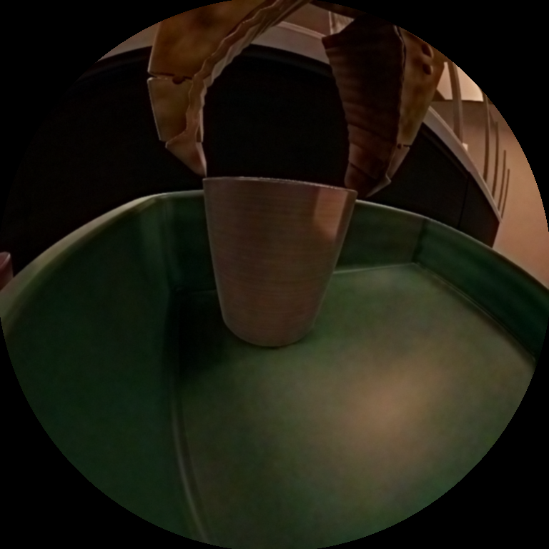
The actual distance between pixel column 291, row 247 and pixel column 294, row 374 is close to 5.8 cm.
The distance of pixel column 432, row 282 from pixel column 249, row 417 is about 23.8 cm.
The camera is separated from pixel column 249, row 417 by 6.0 cm.
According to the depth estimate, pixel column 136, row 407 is 3.4 cm from the camera.
